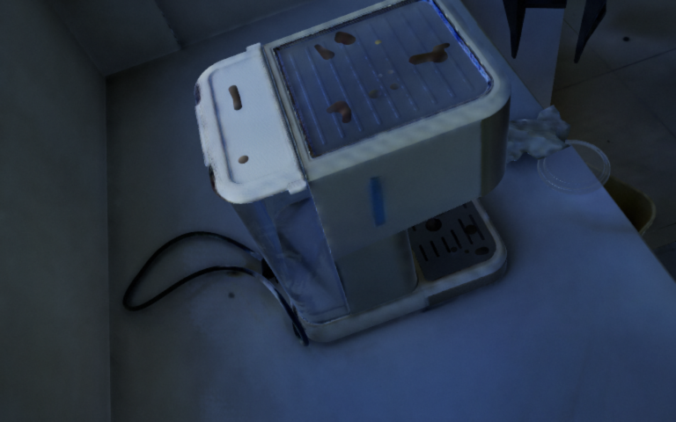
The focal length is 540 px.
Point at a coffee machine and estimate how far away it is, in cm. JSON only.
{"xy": [385, 146], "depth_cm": 41.6}
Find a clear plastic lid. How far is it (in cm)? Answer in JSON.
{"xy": [589, 161], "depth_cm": 69.6}
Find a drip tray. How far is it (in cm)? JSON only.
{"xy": [435, 272], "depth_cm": 61.8}
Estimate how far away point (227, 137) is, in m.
0.46
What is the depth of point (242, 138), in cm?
45.4
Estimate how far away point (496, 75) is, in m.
0.43
